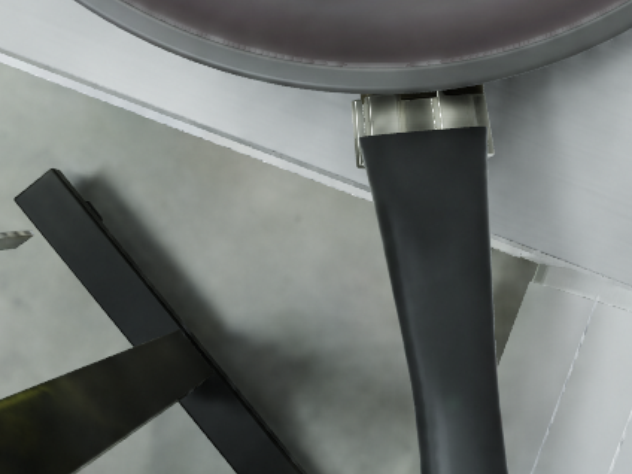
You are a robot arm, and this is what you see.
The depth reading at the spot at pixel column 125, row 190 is 1.27 meters.
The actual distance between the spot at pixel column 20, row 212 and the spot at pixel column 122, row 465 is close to 0.40 meters.
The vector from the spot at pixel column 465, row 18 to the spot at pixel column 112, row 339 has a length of 1.06 meters.
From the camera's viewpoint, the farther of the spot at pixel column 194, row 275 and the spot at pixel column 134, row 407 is the spot at pixel column 194, row 275.
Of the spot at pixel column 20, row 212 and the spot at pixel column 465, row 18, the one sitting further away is the spot at pixel column 20, row 212.
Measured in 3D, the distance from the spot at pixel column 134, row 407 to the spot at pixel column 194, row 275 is 0.40 meters.
